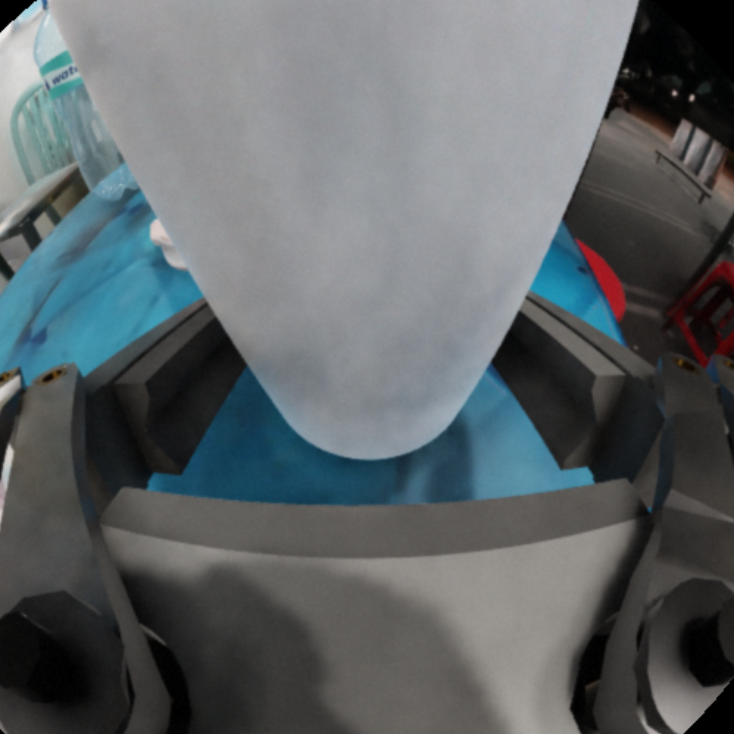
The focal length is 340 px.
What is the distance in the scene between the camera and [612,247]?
135.5 centimetres

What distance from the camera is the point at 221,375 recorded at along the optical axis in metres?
0.082

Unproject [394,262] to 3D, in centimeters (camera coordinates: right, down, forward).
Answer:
(0.3, -1.1, 3.5)

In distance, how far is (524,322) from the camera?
7.5cm

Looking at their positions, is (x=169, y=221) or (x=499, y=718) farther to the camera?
(x=169, y=221)

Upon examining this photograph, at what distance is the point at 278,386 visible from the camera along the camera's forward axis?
2.68 inches

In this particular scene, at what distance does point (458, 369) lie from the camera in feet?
0.200

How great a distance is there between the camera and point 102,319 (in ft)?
0.556

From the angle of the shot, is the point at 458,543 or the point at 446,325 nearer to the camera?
the point at 458,543

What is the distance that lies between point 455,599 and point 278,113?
3.7cm

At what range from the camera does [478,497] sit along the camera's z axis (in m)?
0.116

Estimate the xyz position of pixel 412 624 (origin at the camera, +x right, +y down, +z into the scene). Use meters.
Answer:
(0.003, 0.016, 0.016)

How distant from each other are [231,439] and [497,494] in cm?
10.9

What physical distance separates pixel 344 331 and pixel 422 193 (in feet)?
0.073

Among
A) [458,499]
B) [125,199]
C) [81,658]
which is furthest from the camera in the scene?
[125,199]

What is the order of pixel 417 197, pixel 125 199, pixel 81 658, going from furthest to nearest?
pixel 125 199 > pixel 417 197 > pixel 81 658

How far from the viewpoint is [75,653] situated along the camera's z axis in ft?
0.025

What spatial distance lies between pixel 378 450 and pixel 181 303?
150mm

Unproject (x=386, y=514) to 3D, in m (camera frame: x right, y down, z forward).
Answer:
(0.002, 0.012, 0.025)

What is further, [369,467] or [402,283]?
[369,467]

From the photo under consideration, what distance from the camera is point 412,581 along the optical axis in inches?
0.76

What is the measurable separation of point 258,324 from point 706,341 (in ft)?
6.485
